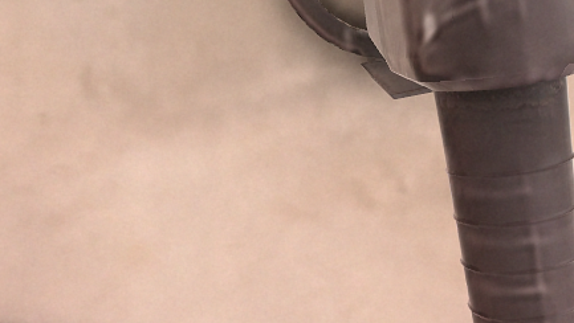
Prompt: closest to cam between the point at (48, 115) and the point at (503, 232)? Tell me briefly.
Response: Closer: the point at (503, 232)

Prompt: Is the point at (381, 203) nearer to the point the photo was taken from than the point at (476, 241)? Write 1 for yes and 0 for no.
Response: 0

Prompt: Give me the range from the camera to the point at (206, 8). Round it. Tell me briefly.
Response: 11 inches from the camera.

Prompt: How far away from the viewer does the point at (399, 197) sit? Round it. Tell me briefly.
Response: Somewhere near 12 inches.

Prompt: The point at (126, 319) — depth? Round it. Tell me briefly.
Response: Close to 12 inches.

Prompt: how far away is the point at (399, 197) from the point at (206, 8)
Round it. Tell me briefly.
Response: It comes to 5 inches.

